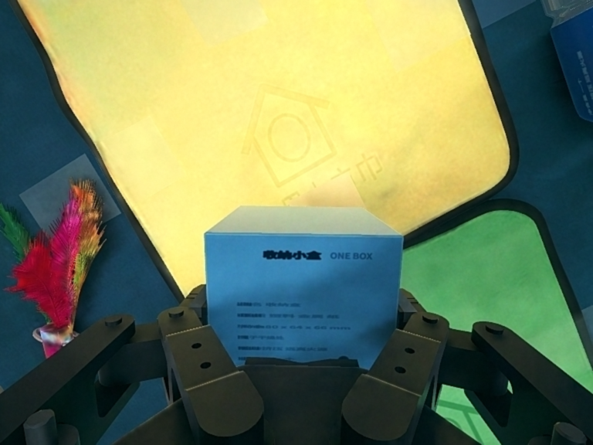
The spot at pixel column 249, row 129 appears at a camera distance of 0.234m.
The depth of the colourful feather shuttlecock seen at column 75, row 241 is 0.238m.
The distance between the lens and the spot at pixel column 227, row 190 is 0.244m.
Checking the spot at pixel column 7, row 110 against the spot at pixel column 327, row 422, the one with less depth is the spot at pixel column 327, row 422.
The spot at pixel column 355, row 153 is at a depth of 0.236m.
